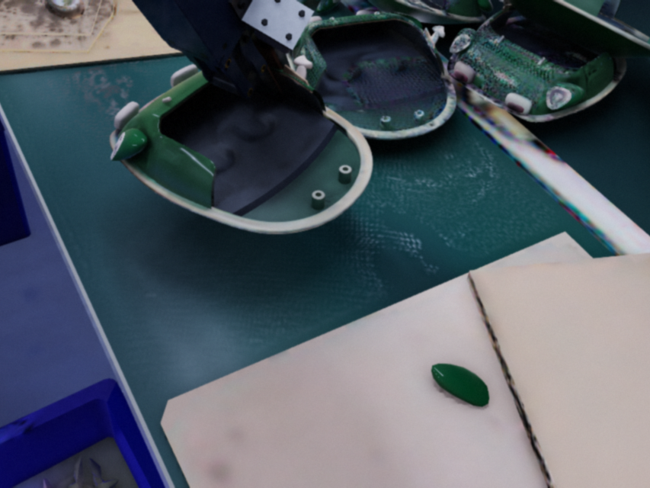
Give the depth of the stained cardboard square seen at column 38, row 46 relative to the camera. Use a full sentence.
The range from the camera to the stained cardboard square seen at column 38, row 46 is 71.6 centimeters.
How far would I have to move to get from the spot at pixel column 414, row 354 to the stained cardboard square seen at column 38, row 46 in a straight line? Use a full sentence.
The vector from the spot at pixel column 414, row 354 to the stained cardboard square seen at column 38, row 46 has a length of 47.8 centimeters.
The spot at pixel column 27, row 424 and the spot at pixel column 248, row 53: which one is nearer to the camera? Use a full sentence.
Of the spot at pixel column 27, row 424 and the spot at pixel column 248, row 53, the camera is closer to the spot at pixel column 248, row 53.
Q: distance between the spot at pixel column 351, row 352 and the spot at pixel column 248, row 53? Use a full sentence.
The 3D distance between the spot at pixel column 351, row 352 and the spot at pixel column 248, row 53 comes to 20.6 centimeters.
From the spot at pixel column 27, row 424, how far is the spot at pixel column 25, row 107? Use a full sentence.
Going straight from the spot at pixel column 27, row 424 to the spot at pixel column 25, row 107 covers 41.4 centimeters.
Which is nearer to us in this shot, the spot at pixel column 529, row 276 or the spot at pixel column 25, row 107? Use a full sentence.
Looking at the spot at pixel column 529, row 276 and the spot at pixel column 25, row 107, the camera sits closer to the spot at pixel column 529, row 276.
